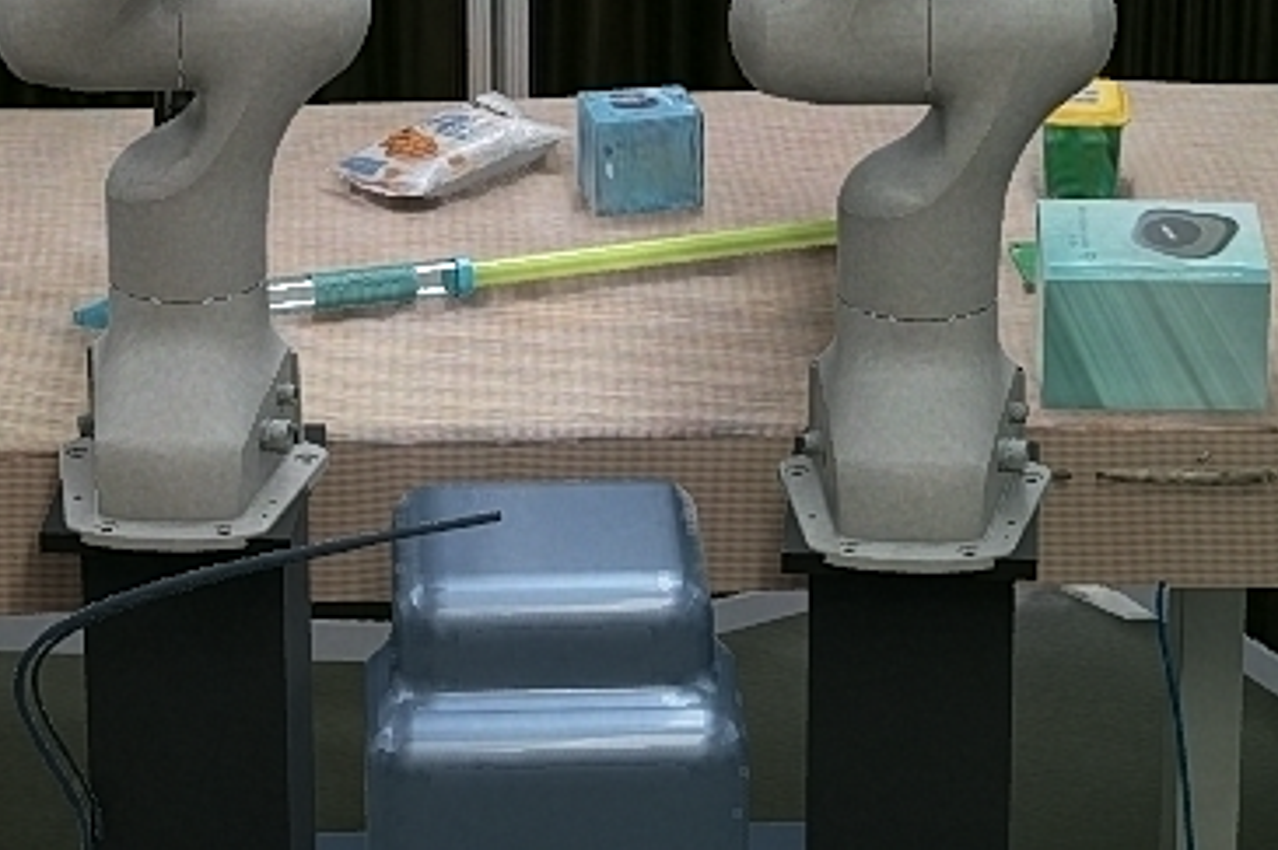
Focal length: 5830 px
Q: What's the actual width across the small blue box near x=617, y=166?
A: 0.3 ft
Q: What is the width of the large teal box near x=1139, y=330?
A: 0.6 ft
